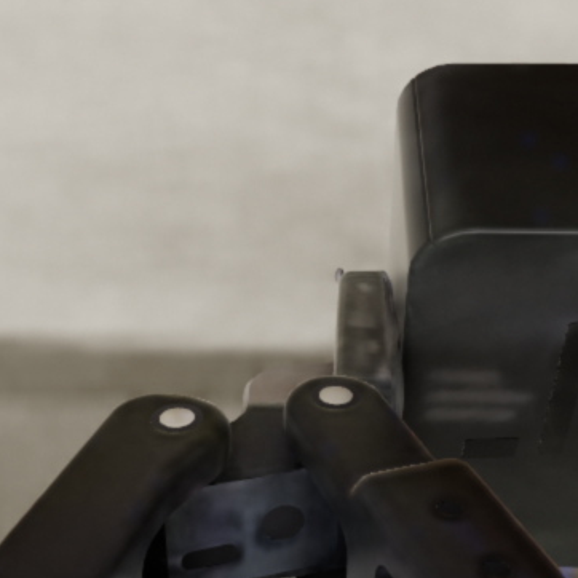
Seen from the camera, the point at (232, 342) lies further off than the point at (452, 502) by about 210 millimeters.
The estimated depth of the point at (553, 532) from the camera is 167 millimeters.
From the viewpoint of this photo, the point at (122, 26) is 264 millimeters away.
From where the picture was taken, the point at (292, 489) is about 121 millimeters away.
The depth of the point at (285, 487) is 121 millimeters.
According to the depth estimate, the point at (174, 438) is 116 millimeters from the camera.
